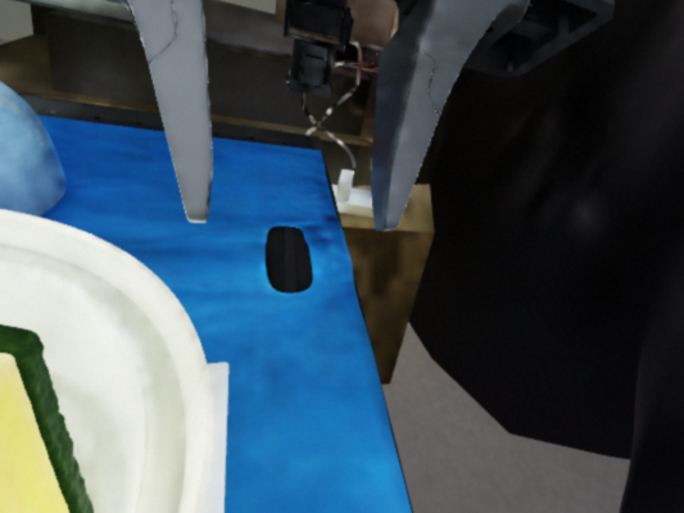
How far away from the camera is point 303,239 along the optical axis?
29.6cm

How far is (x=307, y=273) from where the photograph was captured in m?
0.27

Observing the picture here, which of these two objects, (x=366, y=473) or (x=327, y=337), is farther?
(x=327, y=337)

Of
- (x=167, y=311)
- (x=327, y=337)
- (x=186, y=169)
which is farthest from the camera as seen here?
(x=327, y=337)

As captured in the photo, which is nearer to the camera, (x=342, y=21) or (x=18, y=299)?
(x=18, y=299)

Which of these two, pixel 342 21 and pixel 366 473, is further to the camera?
pixel 342 21

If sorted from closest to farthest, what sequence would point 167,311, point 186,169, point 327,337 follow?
point 186,169 → point 167,311 → point 327,337

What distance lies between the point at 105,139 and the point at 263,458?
302mm

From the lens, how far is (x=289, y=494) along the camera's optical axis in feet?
0.54

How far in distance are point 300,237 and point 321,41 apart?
1.374ft

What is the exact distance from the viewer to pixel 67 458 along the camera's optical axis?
4.91 inches

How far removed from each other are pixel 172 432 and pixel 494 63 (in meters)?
0.17

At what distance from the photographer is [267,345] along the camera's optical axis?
8.52 inches

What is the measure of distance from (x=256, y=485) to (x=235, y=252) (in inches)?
5.43

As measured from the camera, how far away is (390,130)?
0.398ft

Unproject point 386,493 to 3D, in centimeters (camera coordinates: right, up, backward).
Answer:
(2.1, -8.1, -16.4)

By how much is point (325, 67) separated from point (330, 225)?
0.39m

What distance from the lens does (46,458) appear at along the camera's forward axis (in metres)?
0.12

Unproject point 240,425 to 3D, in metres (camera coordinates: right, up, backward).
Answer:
(-0.032, -0.059, -0.184)

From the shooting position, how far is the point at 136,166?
34.6 centimetres

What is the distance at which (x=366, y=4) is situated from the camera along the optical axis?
98.9cm

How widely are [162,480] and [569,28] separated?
17.8 centimetres

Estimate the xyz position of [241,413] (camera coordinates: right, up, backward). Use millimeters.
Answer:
(-32, -56, -188)
